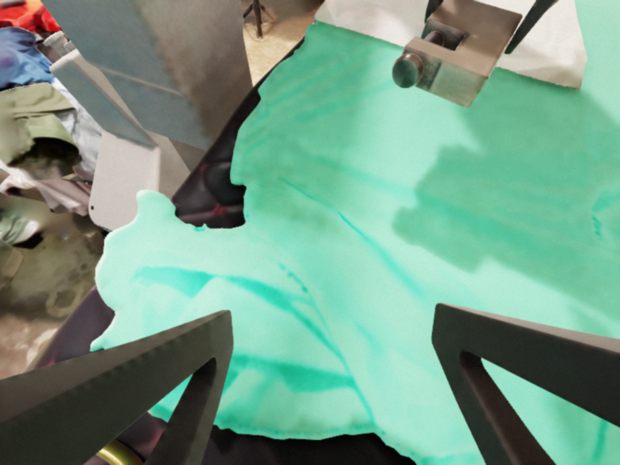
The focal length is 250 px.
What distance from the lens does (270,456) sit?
126 millimetres

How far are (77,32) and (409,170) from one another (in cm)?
42.6

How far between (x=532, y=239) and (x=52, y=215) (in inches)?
56.93

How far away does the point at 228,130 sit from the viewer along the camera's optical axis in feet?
0.715

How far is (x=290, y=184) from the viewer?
183 mm

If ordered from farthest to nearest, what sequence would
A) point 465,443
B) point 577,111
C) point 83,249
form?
point 83,249 > point 577,111 > point 465,443

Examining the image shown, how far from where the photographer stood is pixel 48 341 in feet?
0.480

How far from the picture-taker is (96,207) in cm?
64.7

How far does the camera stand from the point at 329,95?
0.768 feet

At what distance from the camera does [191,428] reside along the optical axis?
57 mm

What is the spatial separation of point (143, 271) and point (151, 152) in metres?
0.571

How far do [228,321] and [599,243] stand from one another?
0.810ft

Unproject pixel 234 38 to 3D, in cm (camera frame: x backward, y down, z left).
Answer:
(-39.1, -30.1, 11.7)

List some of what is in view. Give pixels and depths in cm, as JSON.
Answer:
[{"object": "olive green garment", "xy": [55, 154], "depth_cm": 63.4}, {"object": "brownish grey metal block", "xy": [471, 54], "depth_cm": 13.3}, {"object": "mauve cloth", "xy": [69, 200], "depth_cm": 72.5}]

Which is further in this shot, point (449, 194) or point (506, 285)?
point (449, 194)

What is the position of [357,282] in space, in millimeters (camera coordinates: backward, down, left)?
(-145, 29, -27)

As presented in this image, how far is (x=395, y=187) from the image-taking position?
0.189m

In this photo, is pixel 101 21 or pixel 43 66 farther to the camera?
pixel 43 66
